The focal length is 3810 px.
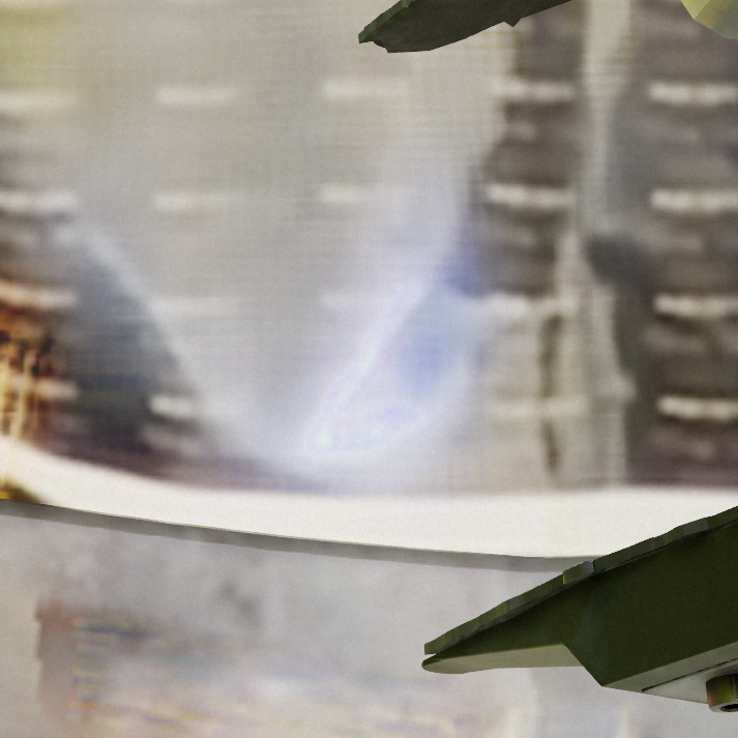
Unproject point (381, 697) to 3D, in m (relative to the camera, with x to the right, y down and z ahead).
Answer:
(0.002, 0.055, 0.639)

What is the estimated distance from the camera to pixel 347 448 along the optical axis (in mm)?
650

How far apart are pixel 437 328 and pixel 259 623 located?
60 mm

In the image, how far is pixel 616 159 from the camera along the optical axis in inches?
26.29

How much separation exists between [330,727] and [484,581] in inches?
1.43

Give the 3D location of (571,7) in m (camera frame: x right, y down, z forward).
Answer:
(0.036, -0.064, 0.677)

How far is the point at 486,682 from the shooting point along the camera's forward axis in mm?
640

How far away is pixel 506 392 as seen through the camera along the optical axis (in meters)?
0.654

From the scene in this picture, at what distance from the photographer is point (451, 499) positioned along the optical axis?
0.647 meters

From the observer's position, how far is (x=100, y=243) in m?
0.662

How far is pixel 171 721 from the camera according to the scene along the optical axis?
2.091 feet

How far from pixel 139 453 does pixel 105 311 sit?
1.05 inches

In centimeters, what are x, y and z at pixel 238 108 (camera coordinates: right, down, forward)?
(-2.3, -4.6, 67.0)

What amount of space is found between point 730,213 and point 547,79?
40 mm

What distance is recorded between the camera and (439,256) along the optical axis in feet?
2.171

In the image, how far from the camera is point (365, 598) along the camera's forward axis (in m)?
0.645

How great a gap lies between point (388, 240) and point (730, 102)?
0.065 meters

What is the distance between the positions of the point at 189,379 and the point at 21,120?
5.7cm
